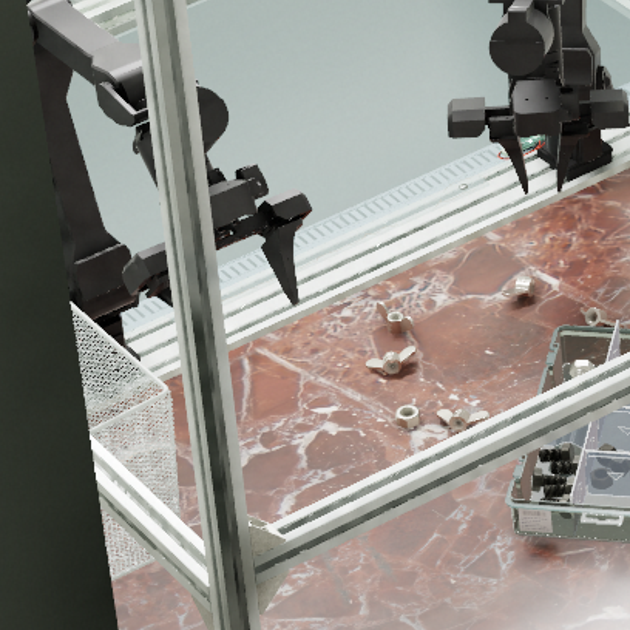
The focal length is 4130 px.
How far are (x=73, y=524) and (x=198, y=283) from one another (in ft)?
0.730

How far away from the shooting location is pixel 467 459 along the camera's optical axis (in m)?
3.530

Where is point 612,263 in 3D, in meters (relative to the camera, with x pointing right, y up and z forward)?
(0.317, 0.055, 4.409)

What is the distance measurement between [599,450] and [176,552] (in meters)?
0.727

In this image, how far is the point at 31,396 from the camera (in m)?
3.222

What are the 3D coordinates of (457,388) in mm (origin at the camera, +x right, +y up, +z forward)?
(147, -75, 4252)

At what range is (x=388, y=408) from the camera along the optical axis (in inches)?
166.70

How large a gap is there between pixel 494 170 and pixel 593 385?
98.9cm

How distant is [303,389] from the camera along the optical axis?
168.20 inches

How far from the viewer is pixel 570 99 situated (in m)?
4.187

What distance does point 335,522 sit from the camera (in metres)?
3.476

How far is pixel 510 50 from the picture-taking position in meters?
4.145

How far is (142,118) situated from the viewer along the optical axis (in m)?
3.894

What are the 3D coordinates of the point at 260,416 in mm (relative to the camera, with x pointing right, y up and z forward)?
(-56, -104, 4242)

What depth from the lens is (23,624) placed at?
333.2 centimetres
